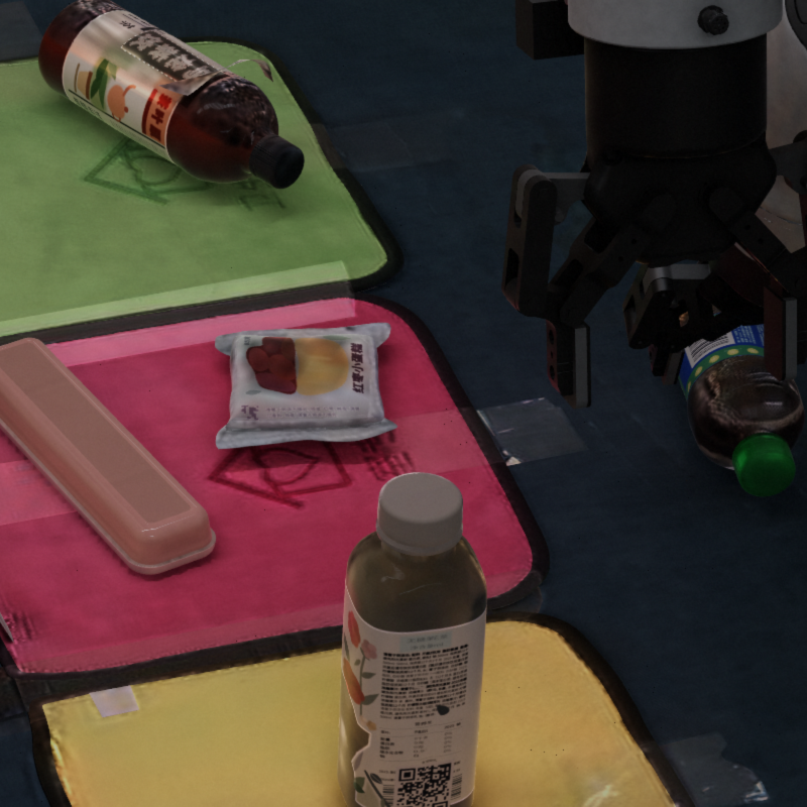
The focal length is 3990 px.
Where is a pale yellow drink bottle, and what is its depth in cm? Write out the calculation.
Position in the image: (431, 739)
Edges: (341, 667), (483, 674)
Apparent size = sqrt((483 - 341)**2 + (674 - 667)**2) = 142 px
True size ~ 6.7 cm
Distance from the camera = focal length * true size / apparent size = 3990 * 6.7 / 142 = 188.3 cm
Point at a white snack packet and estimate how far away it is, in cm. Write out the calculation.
Position in the image: (341, 378)
Edges: (232, 389), (378, 381)
Apparent size = sqrt((378 - 232)**2 + (389 - 381)**2) = 146 px
True size ~ 8.0 cm
Distance from the camera = focal length * true size / apparent size = 3990 * 8.0 / 146 = 218.6 cm
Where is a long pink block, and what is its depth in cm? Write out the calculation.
Position in the image: (173, 523)
Edges: (60, 482), (120, 423)
Apparent size = sqrt((120 - 60)**2 + (482 - 423)**2) = 84 px
True size ~ 4.6 cm
Distance from the camera = focal length * true size / apparent size = 3990 * 4.6 / 84 = 218.5 cm
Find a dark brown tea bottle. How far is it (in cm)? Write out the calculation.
Position in the image: (128, 81)
Edges: (128, 137), (185, 43)
Apparent size = sqrt((185 - 128)**2 + (137 - 43)**2) = 110 px
True size ~ 6.5 cm
Distance from the camera = focal length * true size / apparent size = 3990 * 6.5 / 110 = 235.8 cm
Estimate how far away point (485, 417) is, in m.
2.171
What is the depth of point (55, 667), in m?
1.992
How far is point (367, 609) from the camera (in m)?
1.817
